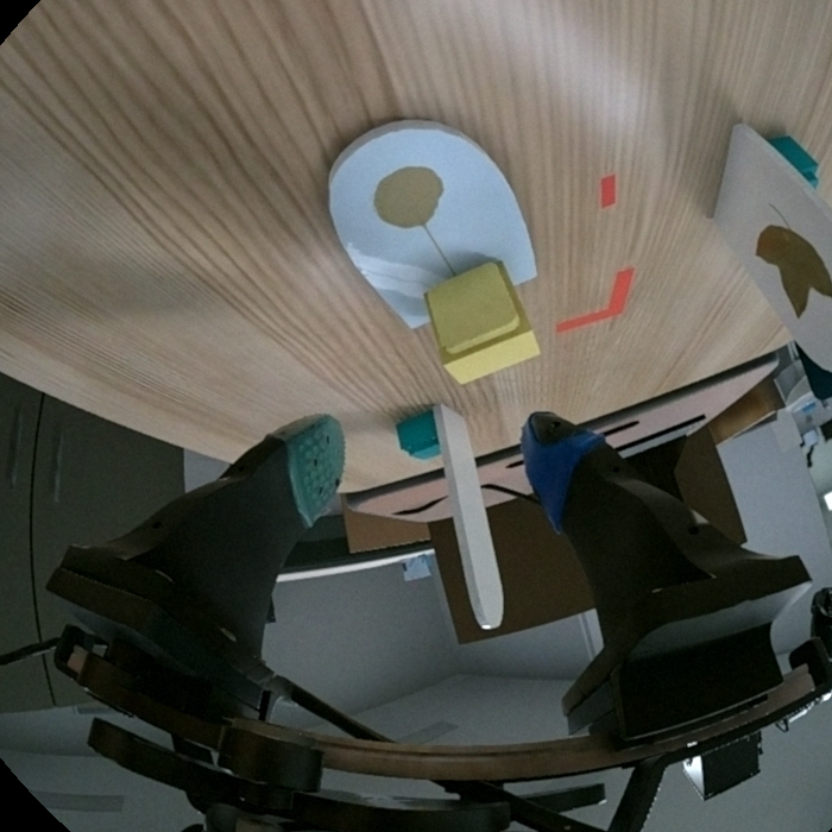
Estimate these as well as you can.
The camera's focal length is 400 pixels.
how far away is the white card at 451,241 from the camera in this shot
Give it in centimetres. Leave out the unit.

12.1

Along the gripper's forward direction, how far do the fingertips have left to point 440,350, in centimetres? Leave out the unit.

2.0

How far does the white card at 451,241 sit to either side of the jaws, in centimetres?

right by 0.5

From the tips of the fingers, how far forward along the approach axis is point 137,354, in centimetres? Leave out the unit.

1.7

hand lined up w/ point 258,215 to within 4 centimeters?

no

